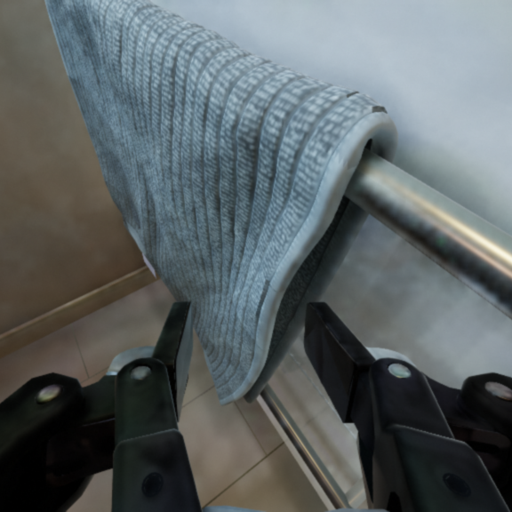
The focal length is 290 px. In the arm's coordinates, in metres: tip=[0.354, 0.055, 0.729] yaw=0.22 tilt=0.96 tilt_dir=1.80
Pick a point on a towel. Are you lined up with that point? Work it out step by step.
Towel: at (228, 230)
Spot straight below the gripper: (227, 451)
Gap right in the picture ≈ -0.007 m
Gap up in the picture ≈ 0.046 m
Picture right, in the arm's axes = (cos(yaw), sin(yaw)) = (cos(0.22), sin(0.22)) = (0.976, 0.218)
Picture up, in the arm's axes = (-sin(yaw), cos(yaw)) = (-0.218, 0.976)
Move = gap right × picture right + gap up × picture up = -0.007 × (0.976, 0.218) + 0.046 × (-0.218, 0.976) = (-0.017, 0.043) m
Target = tip + move = (0.354, 0.055) + (-0.017, 0.043) = (0.337, 0.098) m
Length of the move = √((-0.017)² + 0.043²) = 0.046 m
Lined up (within 0.02 m)? 0.046 ≥ 0.02, so no
